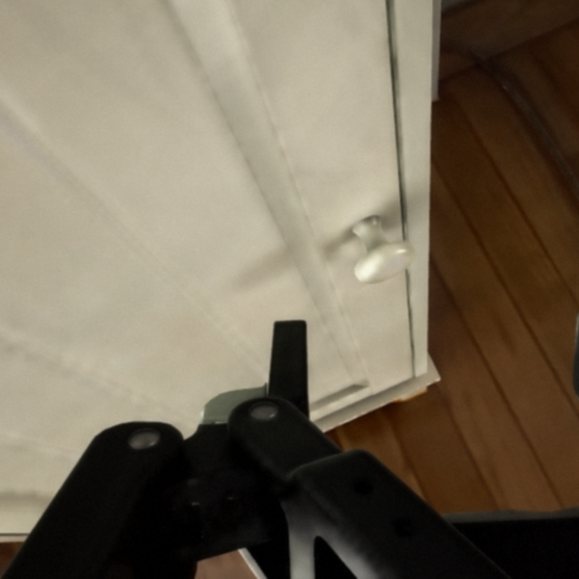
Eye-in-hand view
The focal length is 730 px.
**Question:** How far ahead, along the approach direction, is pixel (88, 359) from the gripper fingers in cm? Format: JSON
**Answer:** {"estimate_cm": 16.5}

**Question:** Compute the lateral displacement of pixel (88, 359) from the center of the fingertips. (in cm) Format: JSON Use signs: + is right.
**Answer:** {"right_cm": -13.2}

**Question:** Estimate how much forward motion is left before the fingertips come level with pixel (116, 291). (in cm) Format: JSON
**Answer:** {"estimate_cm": 12.8}

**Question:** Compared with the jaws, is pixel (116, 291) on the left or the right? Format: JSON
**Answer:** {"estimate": "left"}

